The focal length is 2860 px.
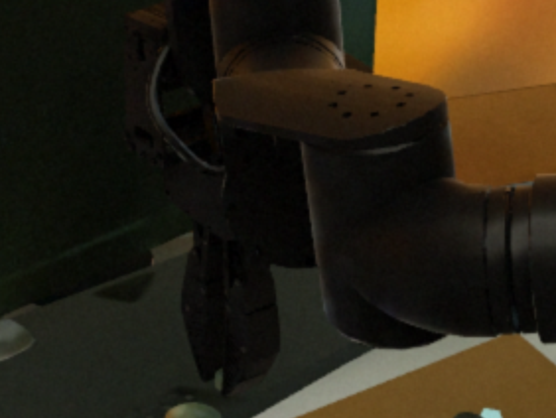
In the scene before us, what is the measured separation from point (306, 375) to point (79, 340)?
6.63 inches

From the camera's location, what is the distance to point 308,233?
1.545 meters

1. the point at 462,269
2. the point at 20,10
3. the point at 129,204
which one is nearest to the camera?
the point at 462,269

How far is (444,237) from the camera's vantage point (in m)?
1.405

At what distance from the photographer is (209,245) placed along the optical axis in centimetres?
185.8

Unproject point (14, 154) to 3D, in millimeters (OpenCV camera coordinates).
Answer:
(-183, -38, 1987)

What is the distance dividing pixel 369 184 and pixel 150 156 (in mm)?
379

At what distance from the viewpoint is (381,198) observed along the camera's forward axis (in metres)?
1.434

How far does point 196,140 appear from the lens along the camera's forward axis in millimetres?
1788

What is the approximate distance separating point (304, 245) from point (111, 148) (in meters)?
0.529

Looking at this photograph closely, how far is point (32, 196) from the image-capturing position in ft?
6.612

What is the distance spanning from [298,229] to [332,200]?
101mm

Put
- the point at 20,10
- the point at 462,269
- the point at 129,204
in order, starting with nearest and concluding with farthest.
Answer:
1. the point at 462,269
2. the point at 20,10
3. the point at 129,204

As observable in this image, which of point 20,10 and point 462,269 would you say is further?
point 20,10

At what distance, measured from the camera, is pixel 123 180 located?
2.078 m

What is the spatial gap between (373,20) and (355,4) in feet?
0.095

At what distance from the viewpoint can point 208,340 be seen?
1.896m

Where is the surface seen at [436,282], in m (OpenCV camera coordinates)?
(0.078, 0.036, 1.407)

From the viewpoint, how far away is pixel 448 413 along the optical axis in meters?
2.042

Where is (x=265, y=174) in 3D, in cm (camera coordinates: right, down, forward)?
(-0.7, -1.8, 153.0)

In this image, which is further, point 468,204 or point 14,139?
point 14,139
